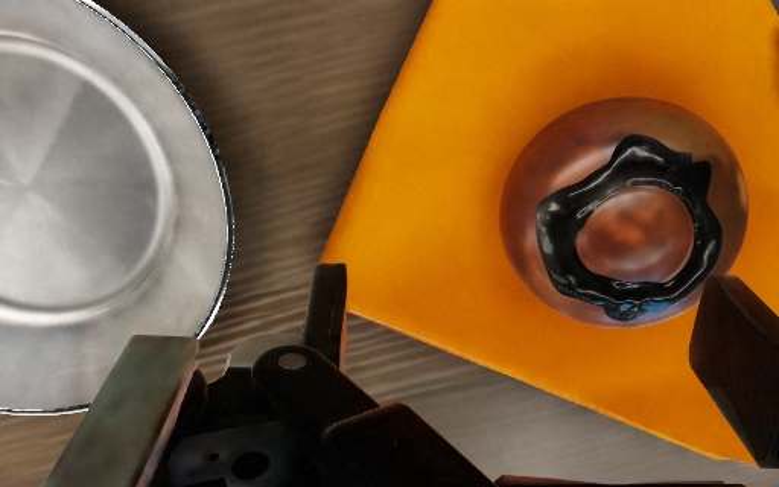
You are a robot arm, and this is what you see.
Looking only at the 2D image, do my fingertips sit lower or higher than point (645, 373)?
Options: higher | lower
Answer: higher
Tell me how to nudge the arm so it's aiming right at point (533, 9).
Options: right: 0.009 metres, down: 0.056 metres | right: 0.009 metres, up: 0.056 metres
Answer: right: 0.009 metres, up: 0.056 metres
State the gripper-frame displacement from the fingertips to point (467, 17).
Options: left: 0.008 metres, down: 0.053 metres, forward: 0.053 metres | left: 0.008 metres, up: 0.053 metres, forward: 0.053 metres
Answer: left: 0.008 metres, up: 0.053 metres, forward: 0.053 metres
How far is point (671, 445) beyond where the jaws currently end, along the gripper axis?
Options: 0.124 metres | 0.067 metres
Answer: 0.067 metres
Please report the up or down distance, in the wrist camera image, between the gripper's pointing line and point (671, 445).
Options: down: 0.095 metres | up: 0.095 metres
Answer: down: 0.095 metres
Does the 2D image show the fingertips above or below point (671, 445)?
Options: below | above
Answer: above
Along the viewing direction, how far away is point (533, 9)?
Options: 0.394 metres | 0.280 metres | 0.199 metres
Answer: 0.199 metres
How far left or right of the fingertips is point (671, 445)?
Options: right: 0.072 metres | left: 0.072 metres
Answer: right: 0.072 metres
